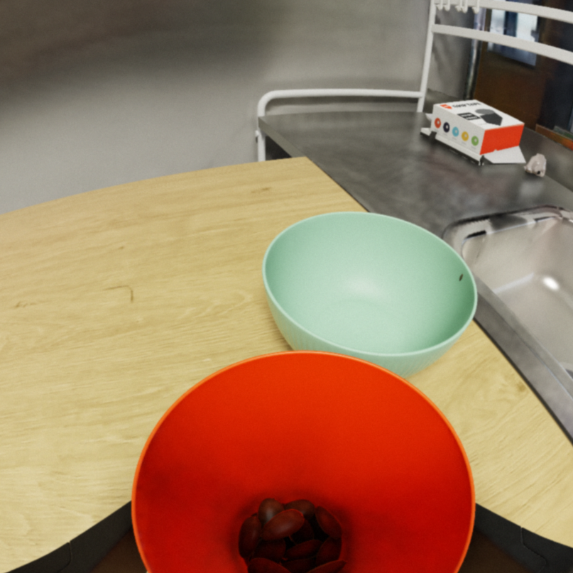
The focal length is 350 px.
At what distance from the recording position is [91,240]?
0.369 m

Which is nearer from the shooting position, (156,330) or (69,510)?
(69,510)

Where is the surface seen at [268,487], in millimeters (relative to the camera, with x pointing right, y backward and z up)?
(-8, -155, -101)

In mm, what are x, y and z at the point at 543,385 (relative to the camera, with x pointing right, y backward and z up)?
(222, -236, -88)

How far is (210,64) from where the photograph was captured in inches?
28.02

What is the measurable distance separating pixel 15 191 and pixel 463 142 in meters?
1.094

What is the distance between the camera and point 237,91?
0.781 meters

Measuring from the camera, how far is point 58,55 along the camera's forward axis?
549 mm

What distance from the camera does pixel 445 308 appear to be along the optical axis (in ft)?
0.802

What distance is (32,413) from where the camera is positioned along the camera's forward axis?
200 millimetres

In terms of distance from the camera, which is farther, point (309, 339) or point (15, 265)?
point (15, 265)

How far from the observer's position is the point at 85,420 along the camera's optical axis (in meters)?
0.203

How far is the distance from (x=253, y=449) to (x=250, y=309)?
0.561 ft

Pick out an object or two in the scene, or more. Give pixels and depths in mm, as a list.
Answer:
- green bowl (351,293): 298 mm

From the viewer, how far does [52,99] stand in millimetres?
608

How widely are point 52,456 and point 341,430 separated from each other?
0.197m

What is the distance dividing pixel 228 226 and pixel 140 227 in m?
0.110

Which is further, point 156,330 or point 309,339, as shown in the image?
point 156,330
